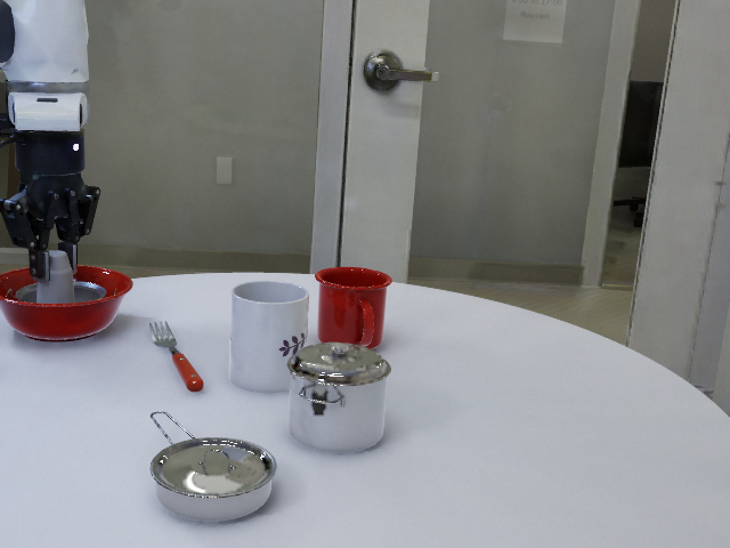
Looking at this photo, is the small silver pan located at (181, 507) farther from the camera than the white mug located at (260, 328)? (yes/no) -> No
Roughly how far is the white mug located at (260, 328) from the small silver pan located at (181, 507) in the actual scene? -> Around 10.3 inches
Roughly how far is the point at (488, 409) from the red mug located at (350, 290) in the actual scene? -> Around 8.5 inches
